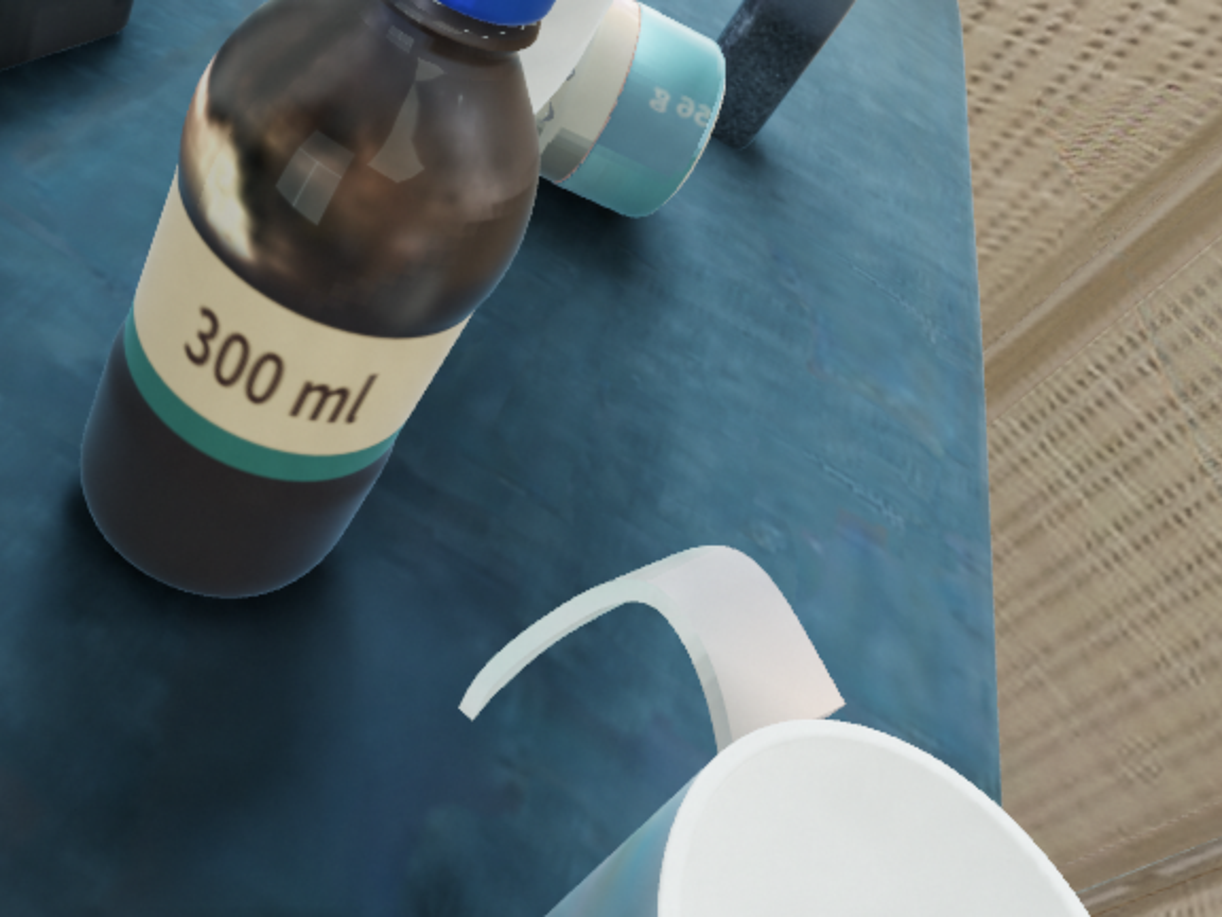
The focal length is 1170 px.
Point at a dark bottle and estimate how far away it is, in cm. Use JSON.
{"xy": [327, 156], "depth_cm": 17.2}
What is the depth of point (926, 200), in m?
0.568
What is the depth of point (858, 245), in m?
0.504
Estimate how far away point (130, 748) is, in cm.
22.6
